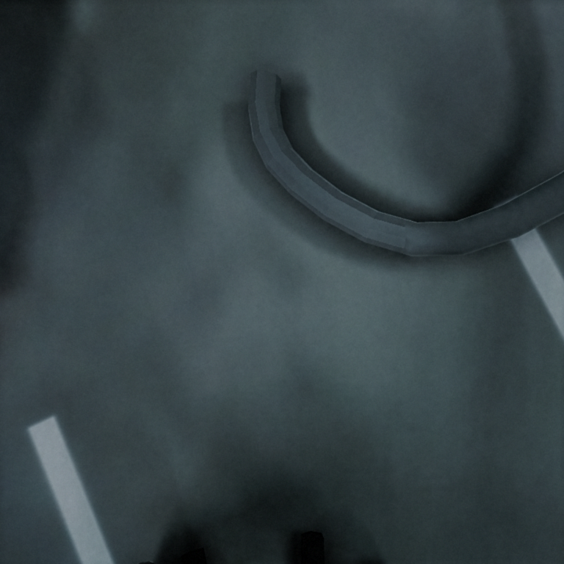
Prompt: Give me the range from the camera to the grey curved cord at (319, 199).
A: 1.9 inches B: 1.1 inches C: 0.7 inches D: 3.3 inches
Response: D

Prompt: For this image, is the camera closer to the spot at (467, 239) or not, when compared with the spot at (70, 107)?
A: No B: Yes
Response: B

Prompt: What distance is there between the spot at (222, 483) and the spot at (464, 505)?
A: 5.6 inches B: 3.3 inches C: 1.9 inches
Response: C

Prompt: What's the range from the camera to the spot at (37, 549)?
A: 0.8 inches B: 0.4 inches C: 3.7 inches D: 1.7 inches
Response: C

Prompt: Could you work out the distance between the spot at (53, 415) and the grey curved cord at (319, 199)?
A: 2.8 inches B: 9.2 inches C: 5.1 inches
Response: A

